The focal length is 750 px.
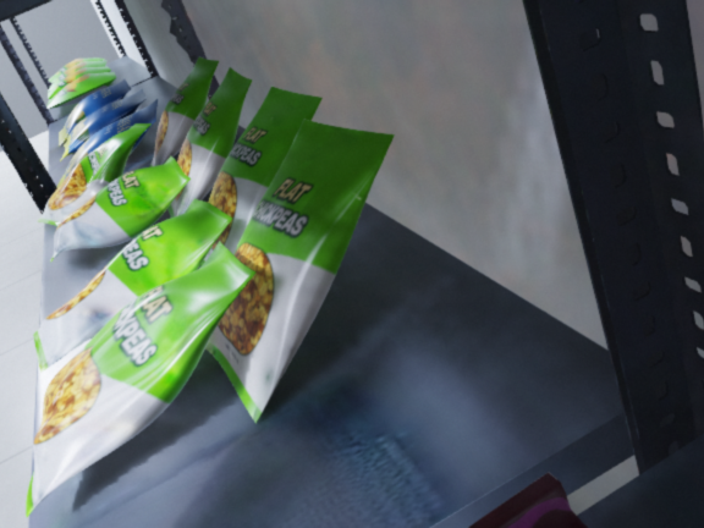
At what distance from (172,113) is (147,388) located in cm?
76.9

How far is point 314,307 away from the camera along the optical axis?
0.533 m

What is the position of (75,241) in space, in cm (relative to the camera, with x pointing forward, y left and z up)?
(93.3, 34.9, 2.8)

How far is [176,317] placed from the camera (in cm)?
53.3

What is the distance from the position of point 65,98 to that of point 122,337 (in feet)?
6.887

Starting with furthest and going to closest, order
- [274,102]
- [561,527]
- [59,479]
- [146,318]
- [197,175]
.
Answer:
[197,175]
[274,102]
[146,318]
[59,479]
[561,527]

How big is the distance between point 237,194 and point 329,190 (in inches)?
8.79

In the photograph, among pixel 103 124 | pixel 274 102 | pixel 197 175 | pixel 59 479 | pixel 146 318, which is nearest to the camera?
pixel 59 479

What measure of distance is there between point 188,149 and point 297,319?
1.706ft

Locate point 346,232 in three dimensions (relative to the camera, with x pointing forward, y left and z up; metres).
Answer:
(0.524, 0.004, 0.022)

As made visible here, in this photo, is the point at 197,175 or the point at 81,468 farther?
the point at 197,175

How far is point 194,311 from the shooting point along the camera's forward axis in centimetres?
52.2

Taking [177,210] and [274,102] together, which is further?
[177,210]

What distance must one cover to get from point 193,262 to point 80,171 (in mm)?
590

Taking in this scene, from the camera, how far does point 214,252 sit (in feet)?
2.091

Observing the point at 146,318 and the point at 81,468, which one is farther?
the point at 146,318

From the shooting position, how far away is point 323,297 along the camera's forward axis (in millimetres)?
538

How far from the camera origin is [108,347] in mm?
548

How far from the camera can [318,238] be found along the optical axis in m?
0.526

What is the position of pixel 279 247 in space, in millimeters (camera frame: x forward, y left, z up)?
(545, 53, 12)

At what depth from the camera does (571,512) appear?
10.56 inches

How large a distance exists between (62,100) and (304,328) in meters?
2.160

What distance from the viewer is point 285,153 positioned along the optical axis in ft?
2.333
